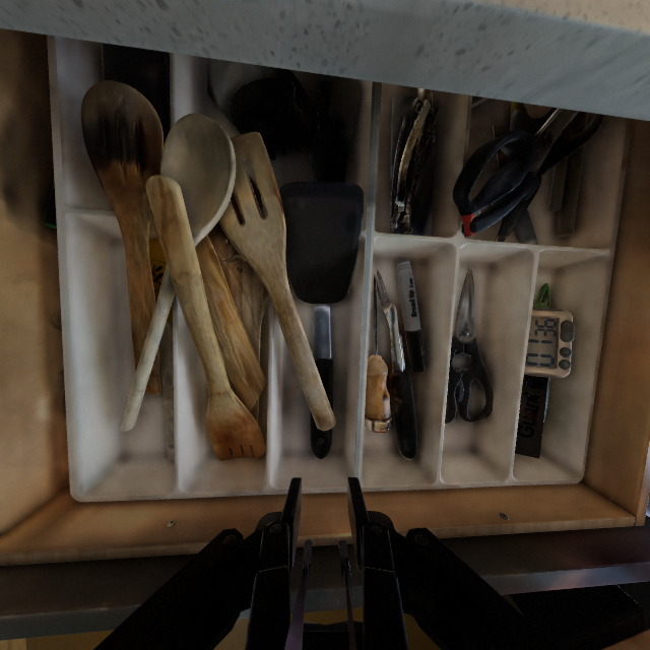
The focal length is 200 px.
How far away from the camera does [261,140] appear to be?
0.554 ft

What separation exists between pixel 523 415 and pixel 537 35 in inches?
13.67

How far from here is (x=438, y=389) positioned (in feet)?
0.748

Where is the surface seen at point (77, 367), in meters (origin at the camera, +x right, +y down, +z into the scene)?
(-0.240, 0.041, 0.194)

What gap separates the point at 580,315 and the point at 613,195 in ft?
0.447

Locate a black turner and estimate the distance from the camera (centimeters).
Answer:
[325,219], 18.7 centimeters

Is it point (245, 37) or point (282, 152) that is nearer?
point (245, 37)

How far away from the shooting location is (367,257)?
0.202 metres

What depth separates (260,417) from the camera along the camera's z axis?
0.250 m

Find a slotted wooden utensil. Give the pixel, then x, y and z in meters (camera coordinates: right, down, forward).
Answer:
(270, 260), at (-0.049, -0.058, 0.181)

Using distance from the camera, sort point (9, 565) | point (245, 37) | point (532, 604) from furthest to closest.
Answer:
point (532, 604) > point (9, 565) > point (245, 37)

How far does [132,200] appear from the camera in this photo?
17.3cm

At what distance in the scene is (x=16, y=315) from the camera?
0.570ft

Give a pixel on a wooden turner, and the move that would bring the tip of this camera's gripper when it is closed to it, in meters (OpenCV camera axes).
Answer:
(168, 202), offset (-0.120, -0.206, 0.019)

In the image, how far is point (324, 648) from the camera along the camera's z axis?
0.056 metres

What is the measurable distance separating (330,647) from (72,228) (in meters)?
0.325

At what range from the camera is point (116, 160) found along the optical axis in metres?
0.162

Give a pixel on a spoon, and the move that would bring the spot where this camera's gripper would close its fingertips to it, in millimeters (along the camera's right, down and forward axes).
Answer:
(196, 174), offset (-106, -237, 30)

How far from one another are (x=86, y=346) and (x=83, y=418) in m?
0.073

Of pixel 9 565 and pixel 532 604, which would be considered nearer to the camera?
pixel 9 565

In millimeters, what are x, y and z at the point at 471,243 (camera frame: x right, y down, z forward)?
(155, -86, 211)
